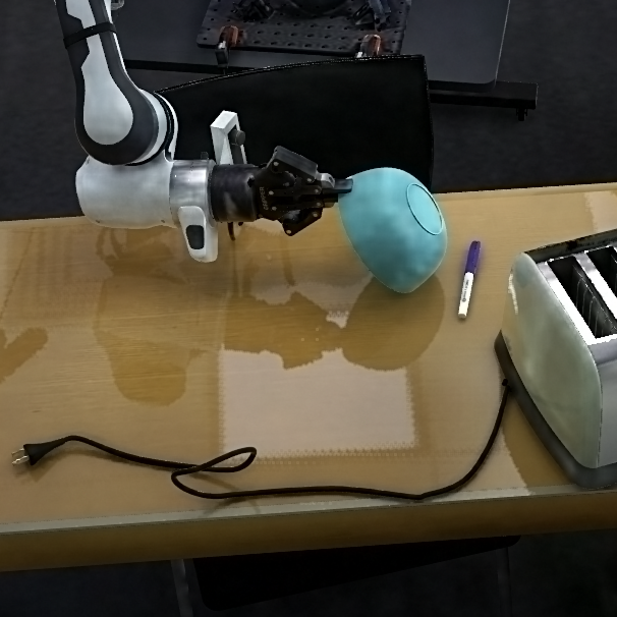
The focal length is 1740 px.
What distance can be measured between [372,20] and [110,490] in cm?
91.4

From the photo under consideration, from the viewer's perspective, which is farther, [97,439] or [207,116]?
[207,116]

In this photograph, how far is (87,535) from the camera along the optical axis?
2009 mm

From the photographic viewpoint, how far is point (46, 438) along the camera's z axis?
2098 mm

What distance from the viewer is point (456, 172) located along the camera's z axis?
3689mm

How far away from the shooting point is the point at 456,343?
2192 millimetres

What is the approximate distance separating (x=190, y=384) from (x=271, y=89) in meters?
0.491

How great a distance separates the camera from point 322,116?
2451mm

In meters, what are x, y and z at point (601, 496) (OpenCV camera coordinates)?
(0.340, 0.218, 2.020)

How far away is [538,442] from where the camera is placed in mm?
2069

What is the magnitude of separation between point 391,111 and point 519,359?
50.9cm

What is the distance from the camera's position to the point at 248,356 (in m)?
2.186

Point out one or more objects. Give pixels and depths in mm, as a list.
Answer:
- black power cord (35, 450): 2052 mm
- teal bowl (406, 235): 2166 mm

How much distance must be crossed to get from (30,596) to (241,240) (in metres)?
0.897

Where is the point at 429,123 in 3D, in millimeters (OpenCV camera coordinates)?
(170, -260, 2445)

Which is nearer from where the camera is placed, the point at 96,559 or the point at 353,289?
the point at 96,559

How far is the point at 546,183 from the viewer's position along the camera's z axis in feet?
11.987

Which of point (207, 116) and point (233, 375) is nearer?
point (233, 375)
